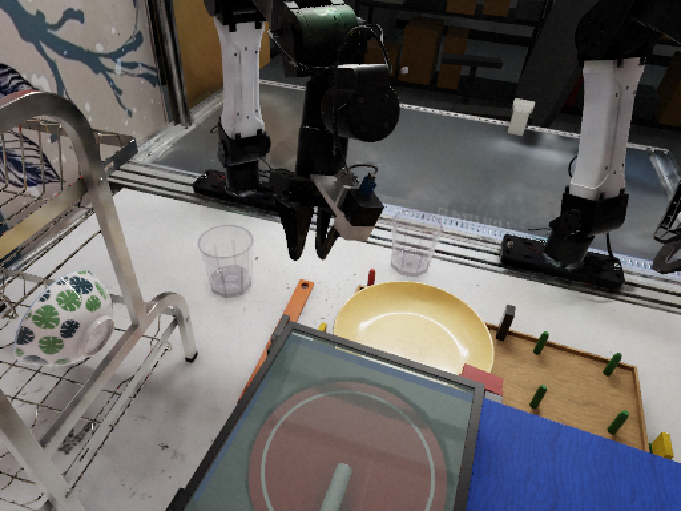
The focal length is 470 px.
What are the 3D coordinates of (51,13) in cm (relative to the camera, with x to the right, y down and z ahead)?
(-48.4, -40.4, 79.3)

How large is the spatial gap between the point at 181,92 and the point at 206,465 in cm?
100.8

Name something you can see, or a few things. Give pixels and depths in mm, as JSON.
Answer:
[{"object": "clear cup", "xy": [406, 254], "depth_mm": 773}, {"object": "metal dish rack", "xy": [73, 128], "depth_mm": 346}, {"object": "leaf-patterned container", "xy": [55, 328], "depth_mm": 510}]

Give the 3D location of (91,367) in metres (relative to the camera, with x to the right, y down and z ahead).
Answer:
(-0.332, 0.150, 0.632)

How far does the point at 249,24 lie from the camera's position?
0.69 meters

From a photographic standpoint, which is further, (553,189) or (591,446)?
(553,189)

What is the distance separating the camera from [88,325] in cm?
53.4

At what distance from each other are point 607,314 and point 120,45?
3.436ft

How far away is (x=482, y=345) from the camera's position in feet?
1.96

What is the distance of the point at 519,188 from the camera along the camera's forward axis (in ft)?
3.49

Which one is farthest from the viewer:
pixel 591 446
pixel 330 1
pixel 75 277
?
pixel 75 277

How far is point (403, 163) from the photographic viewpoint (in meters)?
1.12

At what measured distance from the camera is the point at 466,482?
0.34m

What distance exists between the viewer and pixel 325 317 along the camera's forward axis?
28.56 inches

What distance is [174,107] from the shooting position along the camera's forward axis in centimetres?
116.3

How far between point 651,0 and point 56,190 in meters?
0.98

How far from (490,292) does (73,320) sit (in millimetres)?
606

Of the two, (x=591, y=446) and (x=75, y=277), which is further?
(x=75, y=277)
